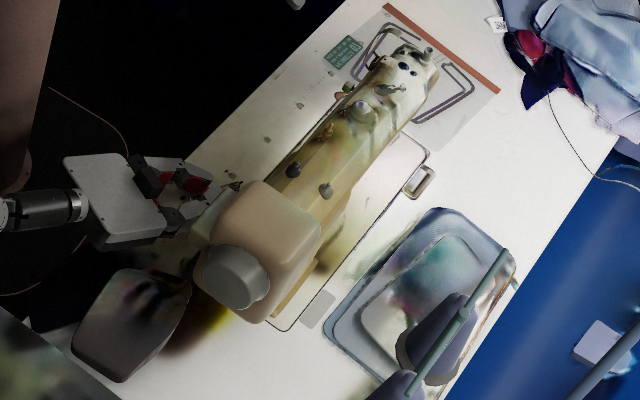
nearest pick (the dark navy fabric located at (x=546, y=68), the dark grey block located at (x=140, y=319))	the dark grey block
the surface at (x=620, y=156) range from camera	2.79 metres
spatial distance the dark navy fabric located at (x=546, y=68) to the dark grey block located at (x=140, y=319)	1.00 metres
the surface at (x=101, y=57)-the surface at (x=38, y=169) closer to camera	the surface at (x=38, y=169)
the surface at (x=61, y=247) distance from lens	2.59 metres
